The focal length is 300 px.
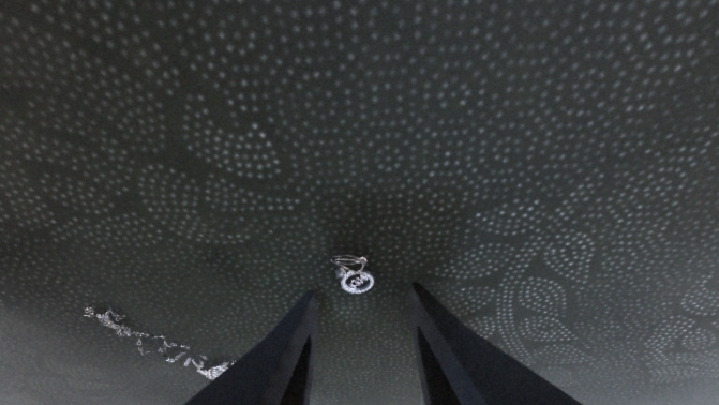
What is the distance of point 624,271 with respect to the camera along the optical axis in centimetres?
11.9

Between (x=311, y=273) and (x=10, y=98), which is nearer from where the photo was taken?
(x=10, y=98)

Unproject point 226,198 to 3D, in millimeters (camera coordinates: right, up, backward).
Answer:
(-42, 1, -93)

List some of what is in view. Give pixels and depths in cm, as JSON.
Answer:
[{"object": "jewellery", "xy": [339, 271], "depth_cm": 11.0}]

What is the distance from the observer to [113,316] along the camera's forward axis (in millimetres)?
129

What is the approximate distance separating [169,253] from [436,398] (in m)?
0.101

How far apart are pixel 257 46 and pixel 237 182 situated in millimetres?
40

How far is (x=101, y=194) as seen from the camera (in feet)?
0.303

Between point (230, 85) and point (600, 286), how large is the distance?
0.155 m

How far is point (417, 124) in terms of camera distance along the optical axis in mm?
80

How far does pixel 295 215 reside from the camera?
3.84 inches

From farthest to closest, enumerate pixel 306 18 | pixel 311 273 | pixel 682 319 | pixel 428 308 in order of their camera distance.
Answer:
pixel 682 319 > pixel 311 273 > pixel 428 308 > pixel 306 18

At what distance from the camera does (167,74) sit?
72 mm

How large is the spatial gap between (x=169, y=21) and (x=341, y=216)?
67mm

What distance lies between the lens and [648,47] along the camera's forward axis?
0.232ft

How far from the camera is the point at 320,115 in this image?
0.078 meters

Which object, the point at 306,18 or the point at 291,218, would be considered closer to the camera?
the point at 306,18

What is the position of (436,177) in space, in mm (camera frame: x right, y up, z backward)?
(23, 8, -90)
